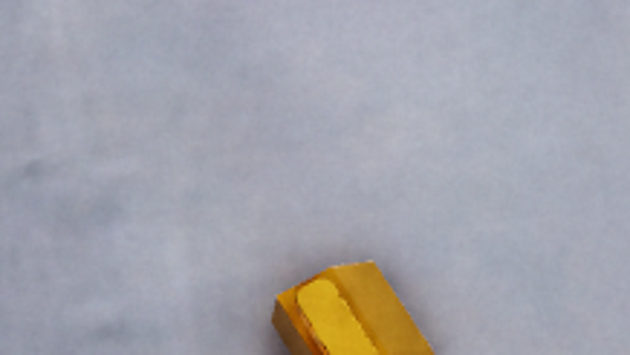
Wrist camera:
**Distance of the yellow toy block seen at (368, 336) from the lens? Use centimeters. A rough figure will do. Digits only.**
33

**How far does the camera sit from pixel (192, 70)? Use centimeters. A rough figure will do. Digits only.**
38

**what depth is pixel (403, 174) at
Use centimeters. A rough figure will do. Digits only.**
37

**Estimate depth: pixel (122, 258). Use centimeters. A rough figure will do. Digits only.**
36

